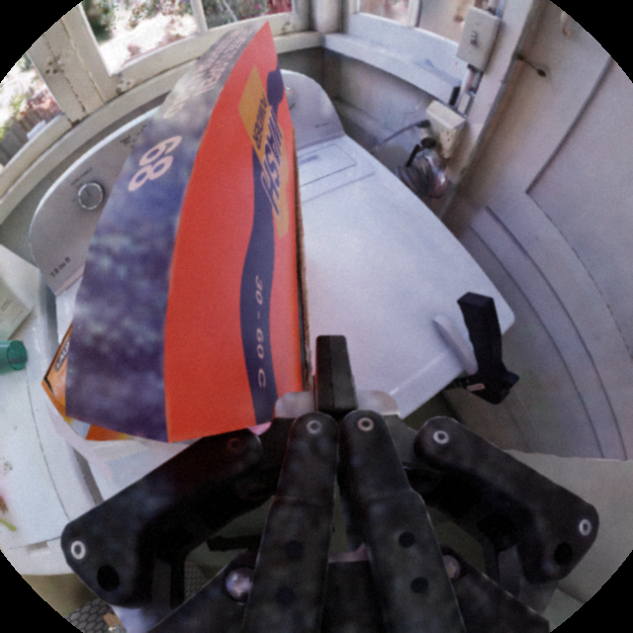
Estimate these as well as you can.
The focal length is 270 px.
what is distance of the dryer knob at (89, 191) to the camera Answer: About 31.9 cm from the camera.
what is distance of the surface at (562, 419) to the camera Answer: About 48.9 cm from the camera.
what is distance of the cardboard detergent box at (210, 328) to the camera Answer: About 4.7 cm from the camera.
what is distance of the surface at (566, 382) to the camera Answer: About 45.0 cm from the camera.
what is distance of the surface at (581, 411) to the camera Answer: About 41.6 cm from the camera.
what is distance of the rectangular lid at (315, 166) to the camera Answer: About 46.4 cm from the camera.
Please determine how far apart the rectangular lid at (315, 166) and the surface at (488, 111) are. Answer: Around 34.8 cm.
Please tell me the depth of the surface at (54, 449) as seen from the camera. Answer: Roughly 29.3 cm from the viewpoint.
